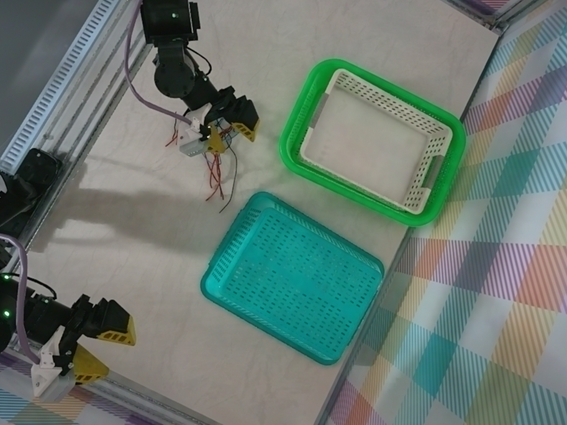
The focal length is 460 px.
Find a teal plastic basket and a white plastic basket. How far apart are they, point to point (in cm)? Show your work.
Teal plastic basket: at (287, 212), depth ≈ 99.5 cm
White plastic basket: at (390, 164), depth ≈ 106.4 cm
Offset in the image plane ≈ 26.0 cm
Depth offset = 106.4 - 99.5 = 6.9 cm
Straight-line distance = √(offset in the image plane² + depth offset²) = √(26.0² + 6.9²) = 26.9 cm
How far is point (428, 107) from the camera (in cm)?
100.4
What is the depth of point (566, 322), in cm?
53.9
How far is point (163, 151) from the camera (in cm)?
101.1
